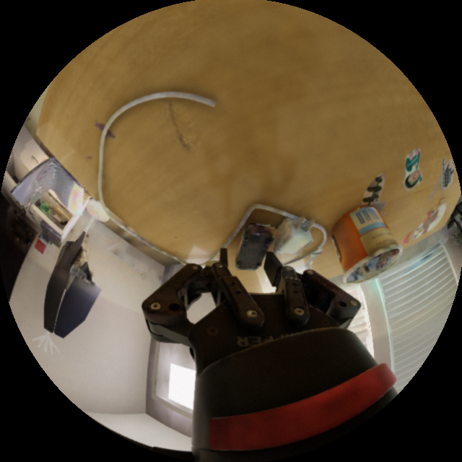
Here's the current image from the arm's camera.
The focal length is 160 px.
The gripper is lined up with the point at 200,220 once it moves 4.8 cm to the left and 3.9 cm up.
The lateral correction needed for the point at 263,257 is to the right.
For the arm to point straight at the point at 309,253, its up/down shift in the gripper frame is 1.3 cm down.
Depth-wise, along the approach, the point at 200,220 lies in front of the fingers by 1.2 cm.
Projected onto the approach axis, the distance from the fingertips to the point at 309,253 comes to 3.1 cm.
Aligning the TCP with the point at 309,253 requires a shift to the right.
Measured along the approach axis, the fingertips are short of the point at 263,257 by 0.9 cm.
